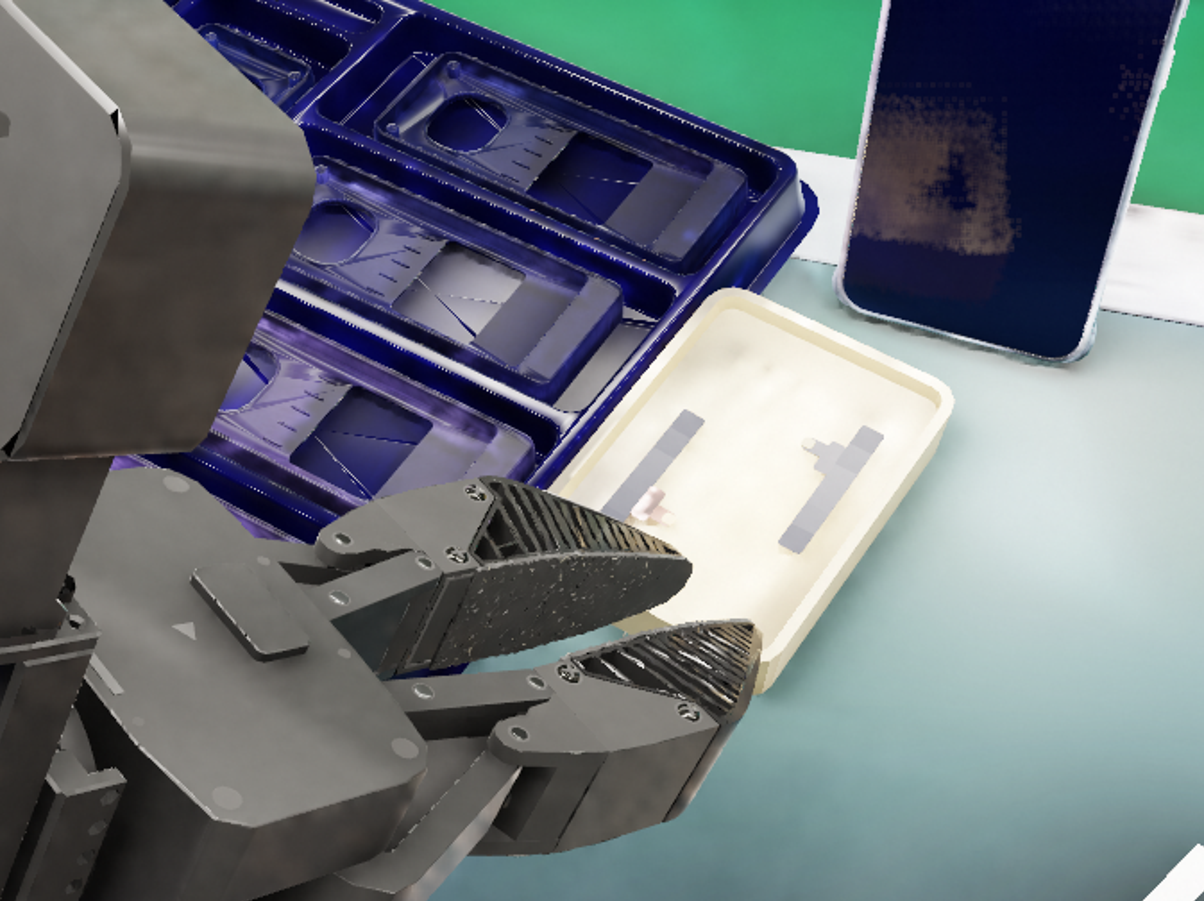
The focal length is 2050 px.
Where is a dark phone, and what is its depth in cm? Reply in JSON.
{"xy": [1036, 213], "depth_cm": 51.8}
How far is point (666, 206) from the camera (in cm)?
57.3
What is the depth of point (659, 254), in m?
0.555
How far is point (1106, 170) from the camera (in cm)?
50.3
